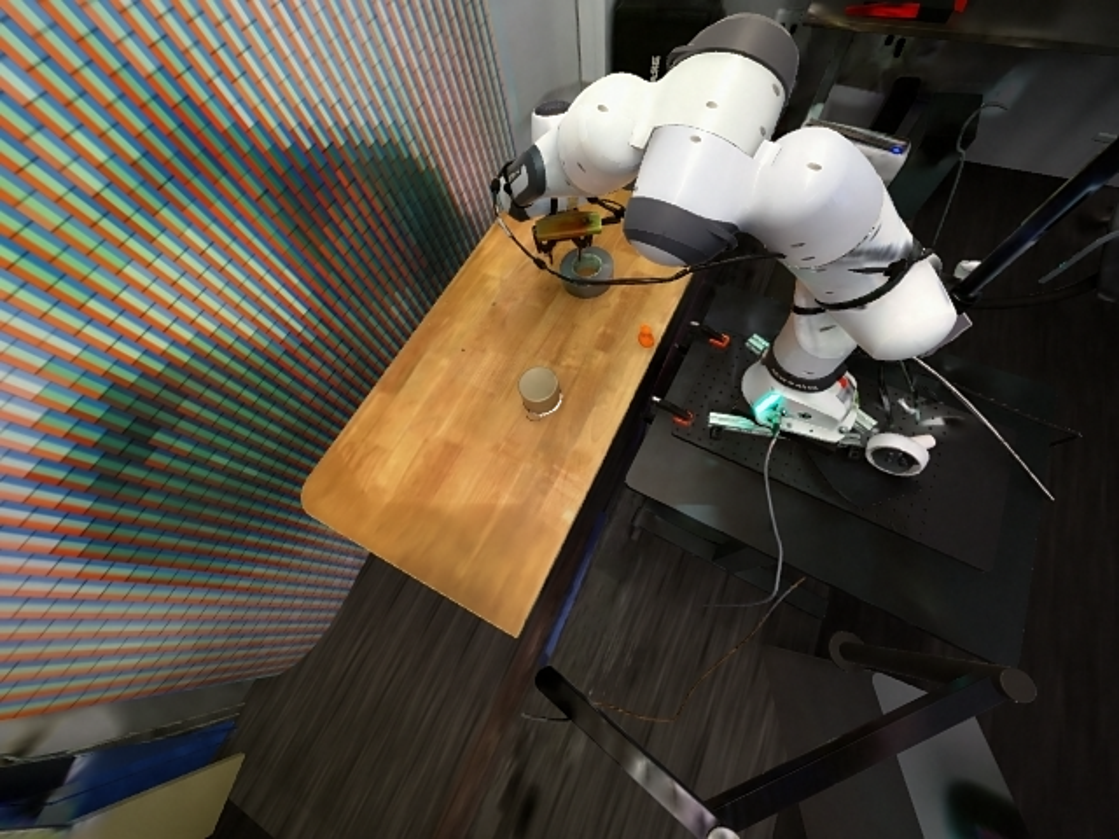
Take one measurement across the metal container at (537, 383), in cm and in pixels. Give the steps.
Real size ~ 11.2 cm
Edge pixels: (532, 367), (547, 413)
Apparent size = sqrt((547 - 532)**2 + (413 - 367)**2) = 48 px
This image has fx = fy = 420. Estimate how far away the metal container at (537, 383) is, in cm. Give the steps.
Depth = focal length * real size / apparent size = 420 * 11.2 / 48 = 98.0 cm
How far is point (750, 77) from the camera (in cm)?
36.1
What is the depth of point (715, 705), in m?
1.309
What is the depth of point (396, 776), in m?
1.319
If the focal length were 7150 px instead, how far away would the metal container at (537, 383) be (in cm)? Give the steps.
Depth = focal length * real size / apparent size = 7150 * 11.2 / 48 = 1668.3 cm
